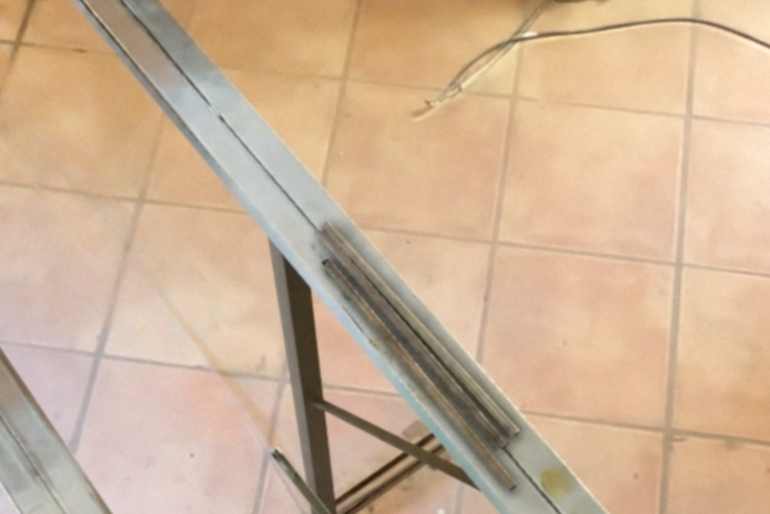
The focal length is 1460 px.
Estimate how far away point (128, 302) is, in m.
2.43
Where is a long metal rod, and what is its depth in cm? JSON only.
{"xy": [303, 485], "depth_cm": 119.0}
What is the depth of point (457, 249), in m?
2.46
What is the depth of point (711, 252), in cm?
244.6
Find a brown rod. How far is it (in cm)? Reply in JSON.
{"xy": [480, 417], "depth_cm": 128.0}
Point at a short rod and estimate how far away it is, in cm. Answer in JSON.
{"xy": [416, 323], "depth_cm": 132.5}
